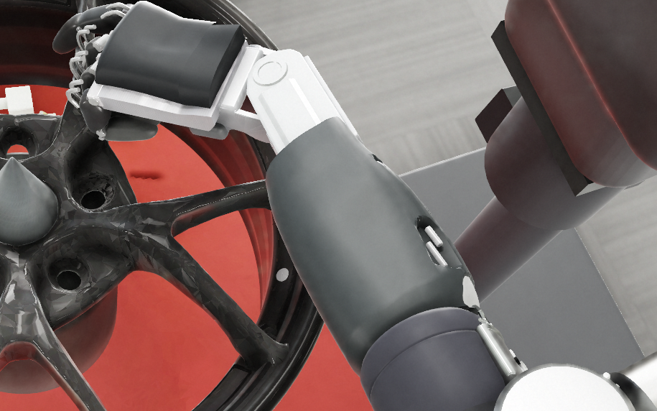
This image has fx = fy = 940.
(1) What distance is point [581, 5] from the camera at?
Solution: 610 mm
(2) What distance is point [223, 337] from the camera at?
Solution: 1381 mm
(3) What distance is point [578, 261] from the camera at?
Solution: 1834 mm
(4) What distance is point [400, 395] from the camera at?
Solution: 417 mm
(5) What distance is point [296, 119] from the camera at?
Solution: 531 mm
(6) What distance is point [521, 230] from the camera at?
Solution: 1147 mm
